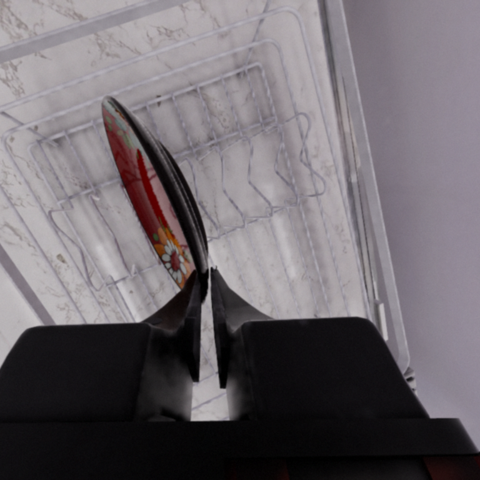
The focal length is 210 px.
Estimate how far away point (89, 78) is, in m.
0.17
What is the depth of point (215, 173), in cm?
27.9
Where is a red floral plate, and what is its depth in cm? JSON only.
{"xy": [154, 209], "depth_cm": 21.2}
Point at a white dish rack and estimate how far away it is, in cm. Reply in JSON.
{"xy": [102, 22], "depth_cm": 13.8}
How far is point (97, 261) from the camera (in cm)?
27.7
